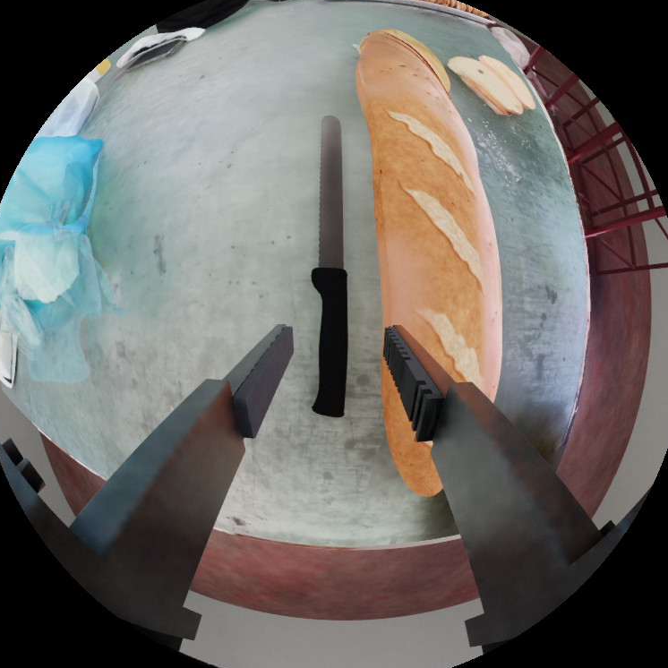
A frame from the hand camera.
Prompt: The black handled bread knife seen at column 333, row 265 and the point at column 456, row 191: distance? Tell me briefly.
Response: Around 4.3 inches, point to point.

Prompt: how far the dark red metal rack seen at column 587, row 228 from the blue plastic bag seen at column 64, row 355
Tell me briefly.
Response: approx 66.7 inches

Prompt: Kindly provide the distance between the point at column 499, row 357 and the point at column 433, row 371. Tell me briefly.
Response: Somewhere around 5.8 inches.

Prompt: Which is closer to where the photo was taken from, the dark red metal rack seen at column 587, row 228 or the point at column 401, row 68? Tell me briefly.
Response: It's the point at column 401, row 68.

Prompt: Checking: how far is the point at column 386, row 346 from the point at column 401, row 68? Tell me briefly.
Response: Close to 9.7 inches.

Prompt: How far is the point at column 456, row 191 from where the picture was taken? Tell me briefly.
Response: Looks like 5.1 inches.

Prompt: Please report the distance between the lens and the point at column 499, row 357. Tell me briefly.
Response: I'd say 6.3 inches.

